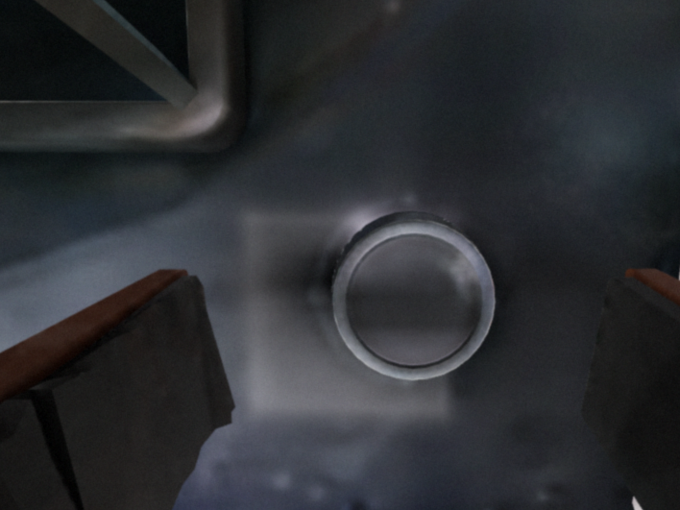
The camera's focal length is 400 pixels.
### How far must I translate sideways so my jaws align with the cooktop knob?
left by 0.2 cm

### How far must I translate sideways so my jaws align with the spot at (337, 279)?
left by 1.6 cm

### How far must I translate sideways so my jaws align with the spot at (551, 342)?
right by 4.9 cm

### How far must I translate sideways so my jaws align with the spot at (366, 439)?
left by 1.1 cm

### What is the forward (approach-axis) distance from the jaw tips to the cooktop knob?
3.9 cm

### How much more must the gripper move forward for its fingers to be level with the spot at (366, 439)?
5.0 cm

